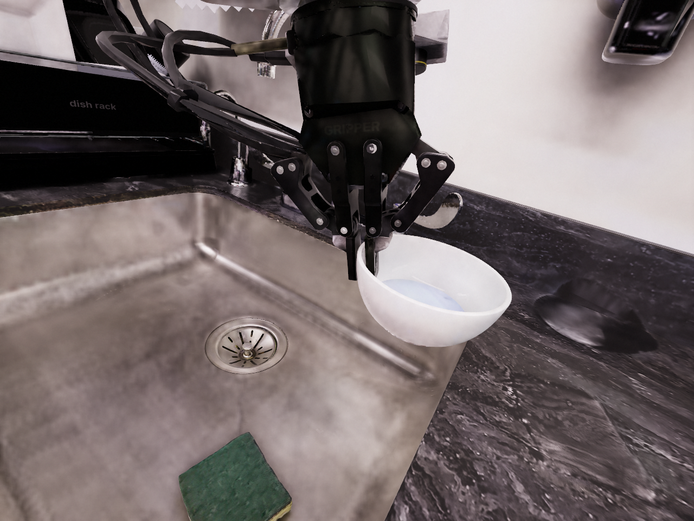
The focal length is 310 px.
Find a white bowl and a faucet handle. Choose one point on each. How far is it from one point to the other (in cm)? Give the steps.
White bowl: at (448, 297), depth: about 28.3 cm
Faucet handle: at (442, 217), depth: about 40.0 cm
Gap in the image plane: about 9.2 cm
Depth gap = 40.0 - 28.3 = 11.7 cm
Distance = sqrt(gap in the image plane^2 + depth gap^2) = sqrt(9.2^2 + 11.7^2) = 14.9 cm
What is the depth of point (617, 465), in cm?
21.8
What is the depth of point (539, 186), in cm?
42.9
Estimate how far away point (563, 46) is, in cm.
37.5
